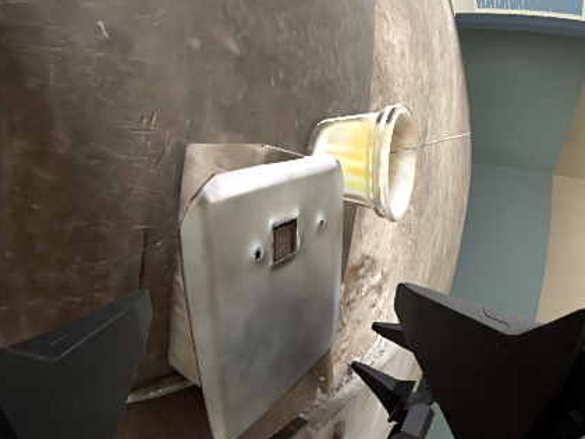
1. Gripper-to-metal plate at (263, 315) alignment offset, please. Report lengths in cm.
Left: 0.0 cm and down: 4.3 cm.
2. For alignment with pixel (149, 48), how should the TCP move sideways and vertically in the tool frame (cm)?
Left: 6.6 cm and up: 10.8 cm.
3. offset fingertips→pixel (294, 156), gripper frame, all three axes
Report lengths in cm.
Right: 1.8 cm, up: 4.2 cm and forward: 9.0 cm.
4. Checking: how far is the metal plate from my camera right now (cm)?
Around 18.1 cm.
